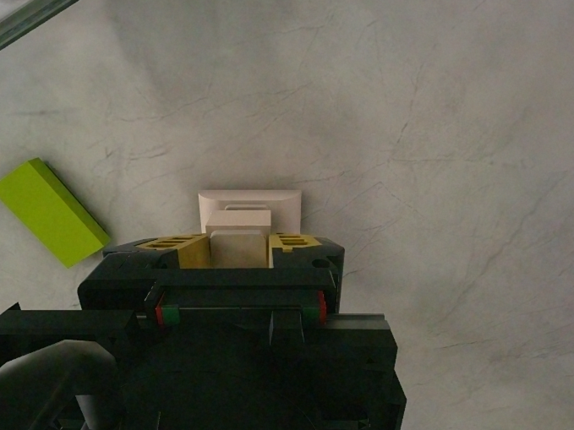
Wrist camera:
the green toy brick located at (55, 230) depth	8 inches
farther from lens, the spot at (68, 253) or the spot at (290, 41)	The spot at (68, 253)
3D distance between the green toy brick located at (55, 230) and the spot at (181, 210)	3 inches
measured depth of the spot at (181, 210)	8 inches
